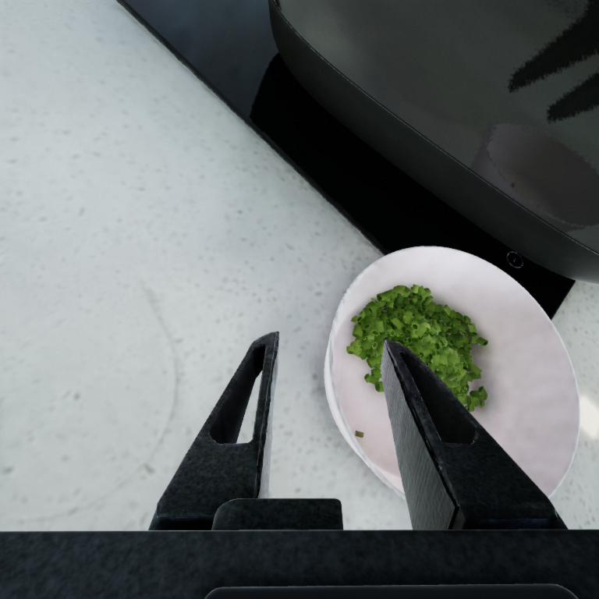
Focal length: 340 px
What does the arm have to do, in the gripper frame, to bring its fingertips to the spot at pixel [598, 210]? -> right: 124 mm / up: 36 mm / forward: 54 mm
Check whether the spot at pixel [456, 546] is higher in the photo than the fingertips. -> no
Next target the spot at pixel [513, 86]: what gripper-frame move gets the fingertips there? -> right: 77 mm / up: 84 mm / forward: 62 mm
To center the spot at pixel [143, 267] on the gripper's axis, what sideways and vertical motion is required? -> left: 93 mm / up: 2 mm
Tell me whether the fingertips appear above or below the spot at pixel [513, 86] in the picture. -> below
